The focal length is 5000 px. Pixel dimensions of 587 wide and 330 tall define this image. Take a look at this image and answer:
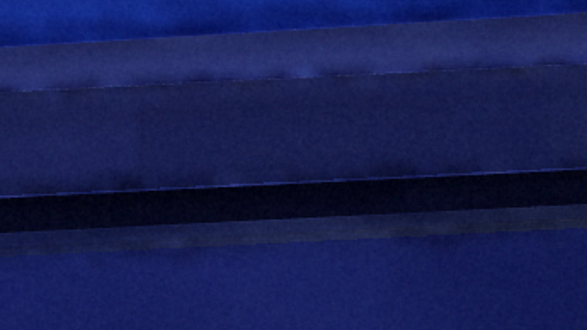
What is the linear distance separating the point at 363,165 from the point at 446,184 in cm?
1.7

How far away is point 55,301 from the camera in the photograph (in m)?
0.659

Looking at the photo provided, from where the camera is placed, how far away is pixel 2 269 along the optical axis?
0.658 m

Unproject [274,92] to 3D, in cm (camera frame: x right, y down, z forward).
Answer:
(-0.3, -1.0, 68.1)

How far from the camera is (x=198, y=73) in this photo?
2.221 ft

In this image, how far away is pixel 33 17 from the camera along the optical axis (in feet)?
2.074

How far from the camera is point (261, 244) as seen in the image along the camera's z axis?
66.0 centimetres

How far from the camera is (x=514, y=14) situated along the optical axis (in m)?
0.642

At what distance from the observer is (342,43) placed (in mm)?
677

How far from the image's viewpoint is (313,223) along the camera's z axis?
0.666 metres

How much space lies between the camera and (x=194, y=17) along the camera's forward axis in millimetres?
635

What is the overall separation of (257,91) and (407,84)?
0.020m

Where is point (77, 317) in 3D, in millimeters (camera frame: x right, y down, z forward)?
(-29, 20, 659)

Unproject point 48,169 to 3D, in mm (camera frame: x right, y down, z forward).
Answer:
(-33, 1, 681)

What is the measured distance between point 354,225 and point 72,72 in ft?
0.147

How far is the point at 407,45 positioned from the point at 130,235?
0.048 metres
